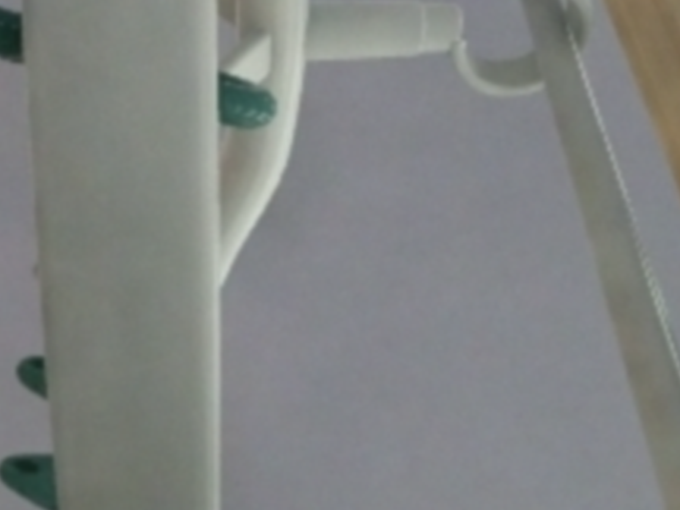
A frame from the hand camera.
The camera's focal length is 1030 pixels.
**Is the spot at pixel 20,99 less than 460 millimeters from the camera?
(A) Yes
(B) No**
(B) No

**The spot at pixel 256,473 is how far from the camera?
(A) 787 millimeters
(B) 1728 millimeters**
(A) 787 millimeters

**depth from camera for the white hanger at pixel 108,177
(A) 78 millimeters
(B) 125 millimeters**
(A) 78 millimeters

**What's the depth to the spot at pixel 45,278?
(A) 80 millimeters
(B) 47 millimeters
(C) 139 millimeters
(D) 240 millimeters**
(A) 80 millimeters

